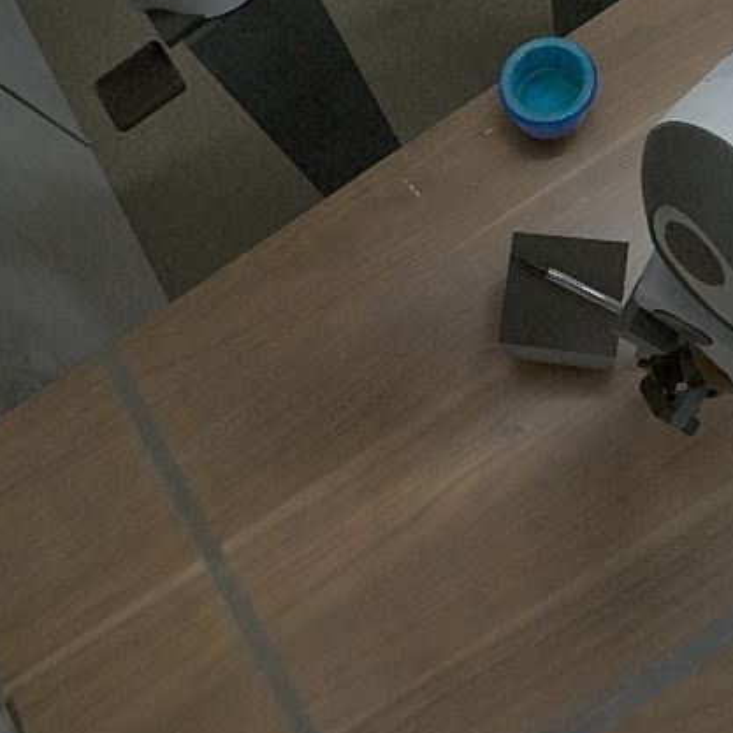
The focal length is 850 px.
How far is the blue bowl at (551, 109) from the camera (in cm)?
69.9
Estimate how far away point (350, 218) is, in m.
0.765
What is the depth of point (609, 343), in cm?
62.0
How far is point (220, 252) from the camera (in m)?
1.755
